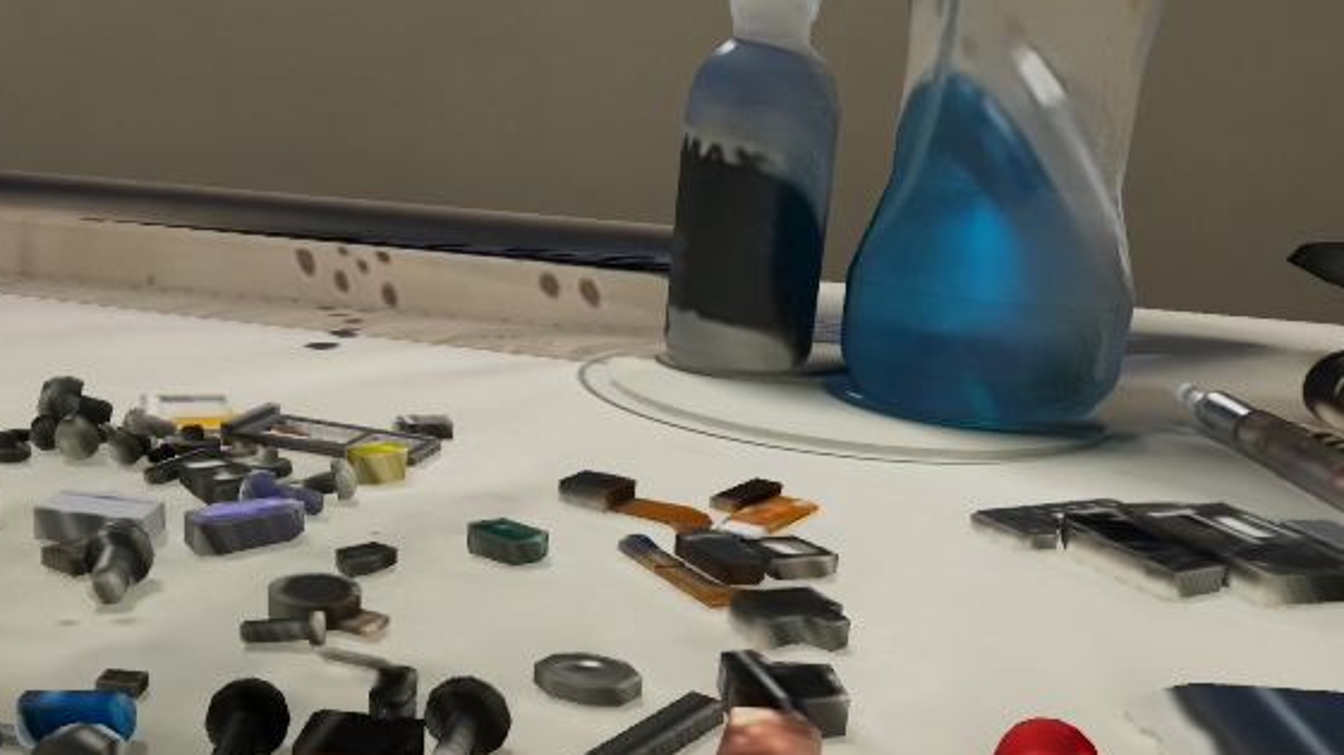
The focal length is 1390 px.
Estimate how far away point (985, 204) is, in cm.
26.2
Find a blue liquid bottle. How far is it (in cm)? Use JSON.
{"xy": [1014, 202], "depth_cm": 26.1}
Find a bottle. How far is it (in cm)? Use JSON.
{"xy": [741, 226], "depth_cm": 28.8}
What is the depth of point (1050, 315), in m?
0.261
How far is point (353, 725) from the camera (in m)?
0.121
